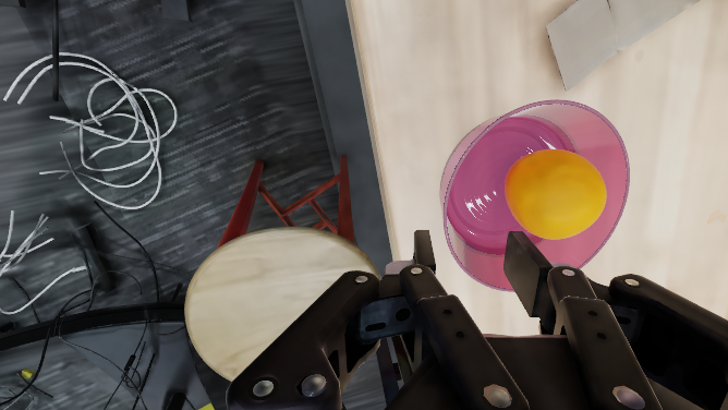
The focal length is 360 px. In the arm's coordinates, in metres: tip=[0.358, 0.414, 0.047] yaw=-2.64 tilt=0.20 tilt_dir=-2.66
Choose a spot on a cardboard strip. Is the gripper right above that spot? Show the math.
Cardboard strip: at (580, 43)
Going straight down, the gripper lands at: (420, 194)
Error right in the picture ≈ 0.096 m
Error up in the picture ≈ 0.096 m
Picture right, in the arm's axes = (cos(yaw), sin(yaw)) = (cos(-2.64), sin(-2.64)) = (-0.877, -0.481)
Picture up, in the arm's axes = (-sin(yaw), cos(yaw)) = (0.481, -0.877)
Move = error right * picture right + error up * picture up = 0.096 * (-0.877, -0.481) + 0.096 * (0.481, -0.877) = (-0.038, -0.130) m
Goal = tip + move = (0.358, 0.414) + (-0.038, -0.130) = (0.320, 0.284) m
Length of the move = sqrt((-0.038)^2 + (-0.130)^2) = 0.135 m
Lined up (within 0.02 m)? 0.135 >= 0.02, so no
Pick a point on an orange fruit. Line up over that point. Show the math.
Orange fruit: at (538, 202)
Going straight down, the gripper lands at: (420, 194)
Error right in the picture ≈ 0.060 m
Error up in the picture ≈ 0.007 m (measured in the arm's xy plane; from this camera angle, the point appears below the landing spot)
Picture right, in the arm's axes = (cos(yaw), sin(yaw)) = (cos(-2.64), sin(-2.64)) = (-0.877, -0.481)
Picture up, in the arm's axes = (-sin(yaw), cos(yaw)) = (0.481, -0.877)
Move = error right * picture right + error up * picture up = 0.060 * (-0.877, -0.481) + 0.007 * (0.481, -0.877) = (-0.049, -0.035) m
Goal = tip + move = (0.358, 0.414) + (-0.049, -0.035) = (0.309, 0.379) m
Length of the move = sqrt((-0.049)^2 + (-0.035)^2) = 0.060 m
Lined up to begin with (within 0.02 m)? 0.060 >= 0.02, so no
